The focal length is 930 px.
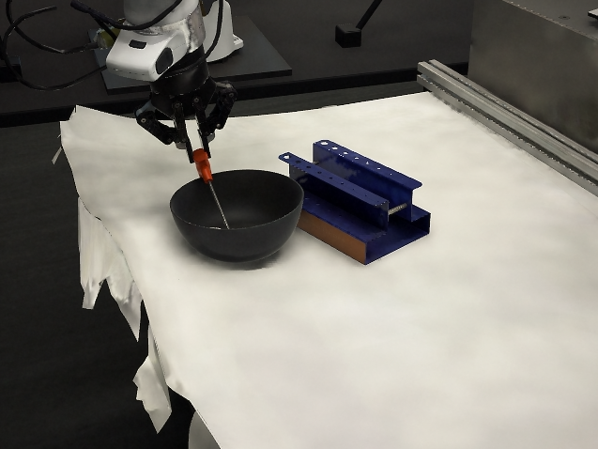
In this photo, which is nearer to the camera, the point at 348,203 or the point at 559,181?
the point at 348,203

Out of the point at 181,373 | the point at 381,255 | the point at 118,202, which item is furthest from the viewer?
the point at 118,202

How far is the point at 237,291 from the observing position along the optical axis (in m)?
1.110

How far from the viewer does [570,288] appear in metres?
1.124

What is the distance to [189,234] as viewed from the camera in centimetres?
114.2

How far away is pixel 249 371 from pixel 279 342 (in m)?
0.060

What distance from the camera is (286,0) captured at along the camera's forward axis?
7.008ft

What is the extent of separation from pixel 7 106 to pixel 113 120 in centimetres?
24.9

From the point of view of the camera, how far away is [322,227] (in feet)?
3.972

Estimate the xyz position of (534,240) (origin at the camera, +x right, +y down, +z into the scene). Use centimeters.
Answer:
(31.1, 2.2, 122.4)

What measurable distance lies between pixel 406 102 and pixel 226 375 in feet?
2.658

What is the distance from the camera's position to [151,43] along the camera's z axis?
105.0 cm

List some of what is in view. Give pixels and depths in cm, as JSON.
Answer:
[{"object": "blue metal tool holder", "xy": [341, 186], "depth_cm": 118.3}]

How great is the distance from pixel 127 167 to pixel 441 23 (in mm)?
914

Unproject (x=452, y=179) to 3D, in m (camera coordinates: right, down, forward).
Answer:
(0.228, -0.066, 1.380)

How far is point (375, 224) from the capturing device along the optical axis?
1.187m

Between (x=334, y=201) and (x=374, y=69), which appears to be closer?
(x=334, y=201)

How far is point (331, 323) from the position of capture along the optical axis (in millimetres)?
1062
